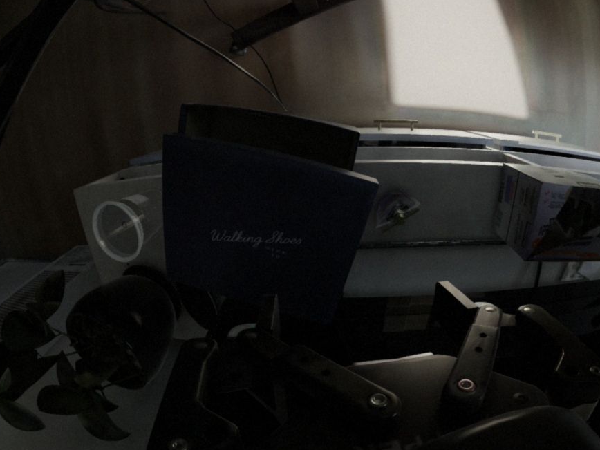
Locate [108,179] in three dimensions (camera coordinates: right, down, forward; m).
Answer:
(-0.546, -0.135, 0.743)

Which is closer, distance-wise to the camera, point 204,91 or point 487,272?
point 487,272

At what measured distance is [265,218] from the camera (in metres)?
0.439

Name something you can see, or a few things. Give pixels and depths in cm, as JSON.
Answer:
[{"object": "dark blue box", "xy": [295, 237], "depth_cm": 44.6}, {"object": "cardboard box", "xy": [525, 205], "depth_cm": 40.6}, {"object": "potted plant", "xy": [139, 341], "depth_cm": 48.4}]

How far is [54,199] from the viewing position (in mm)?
1384

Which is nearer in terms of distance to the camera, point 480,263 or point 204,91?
point 480,263

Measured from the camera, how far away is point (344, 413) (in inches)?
2.56

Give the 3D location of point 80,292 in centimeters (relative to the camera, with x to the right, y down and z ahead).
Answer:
(-89.7, 26.7, 99.4)

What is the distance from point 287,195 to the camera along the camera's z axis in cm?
41.6

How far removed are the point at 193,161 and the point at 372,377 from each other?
1.299 ft

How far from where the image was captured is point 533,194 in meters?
0.382

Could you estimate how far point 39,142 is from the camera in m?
1.259

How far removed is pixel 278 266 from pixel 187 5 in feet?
3.765

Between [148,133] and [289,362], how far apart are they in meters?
1.350

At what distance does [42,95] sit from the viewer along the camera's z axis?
1.151 m

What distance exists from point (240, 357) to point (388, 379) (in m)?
0.053

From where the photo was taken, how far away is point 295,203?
0.420 metres
